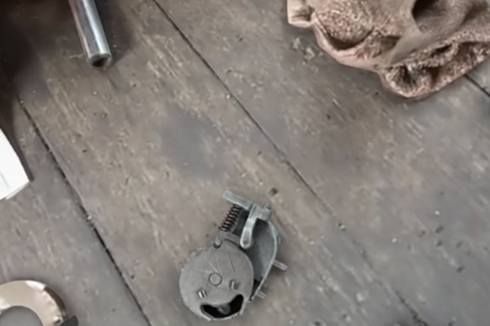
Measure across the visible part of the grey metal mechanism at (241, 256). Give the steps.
Actual span ≈ 10.0 cm
Endpoints: (206, 320), (270, 204)
Span in the image = sqrt((270 - 206)^2 + (320 - 204)^2) = 132 px
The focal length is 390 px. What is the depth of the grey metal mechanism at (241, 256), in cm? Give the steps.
Distance from the camera = focal length * actual span / span in the image = 390 * 10.0 / 132 = 29.5 cm
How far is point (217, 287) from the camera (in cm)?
29.8
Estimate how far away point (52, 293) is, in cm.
34.3
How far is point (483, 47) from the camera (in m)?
0.351
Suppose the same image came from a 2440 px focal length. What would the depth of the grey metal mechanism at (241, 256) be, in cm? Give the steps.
Distance from the camera = focal length * actual span / span in the image = 2440 * 10.0 / 132 = 184.8 cm
